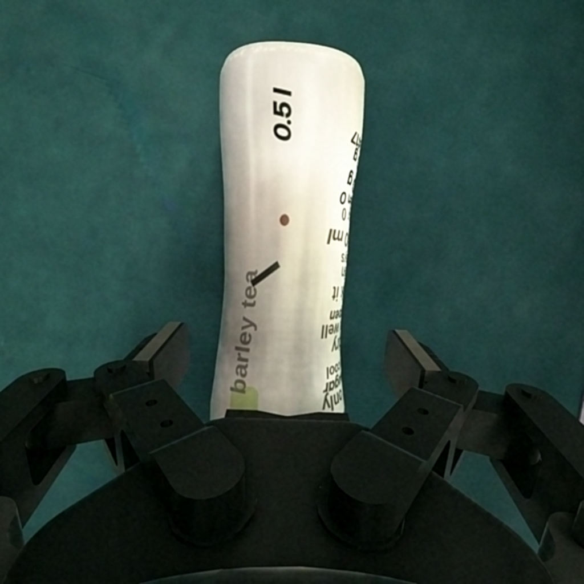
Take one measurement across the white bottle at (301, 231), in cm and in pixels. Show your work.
True span: about 5.0 cm
Opposite edges: (224, 230), (348, 233)
Span in pixels = sqrt((348 - 224)^2 + (233 - 230)^2) = 124 px
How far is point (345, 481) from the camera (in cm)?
5.4
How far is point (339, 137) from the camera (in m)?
0.124
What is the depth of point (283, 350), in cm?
12.9
